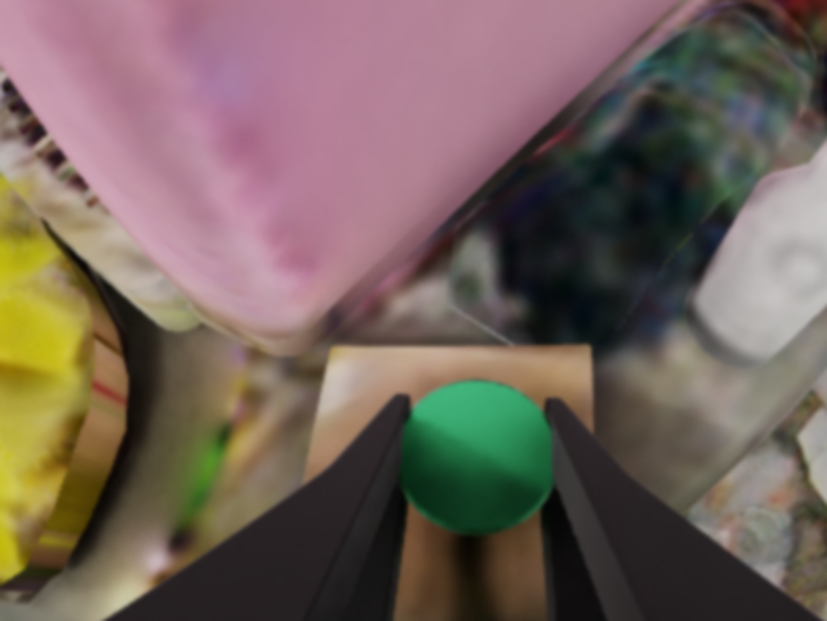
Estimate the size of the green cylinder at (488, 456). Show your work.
True span ≈ 2.6 cm
Edge pixels: (401, 456), (551, 456)
Span in pixels = 551 - 401 = 150 px
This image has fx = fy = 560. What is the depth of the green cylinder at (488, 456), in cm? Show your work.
Distance = focal length · true span / span in pixels = 560 · 2.6 / 150 = 9.7 cm
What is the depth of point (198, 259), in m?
0.10
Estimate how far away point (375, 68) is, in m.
0.10
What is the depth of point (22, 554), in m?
0.10
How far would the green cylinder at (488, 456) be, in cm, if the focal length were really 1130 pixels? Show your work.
Distance = focal length · true span / span in pixels = 1130 · 2.6 / 150 = 19.6 cm
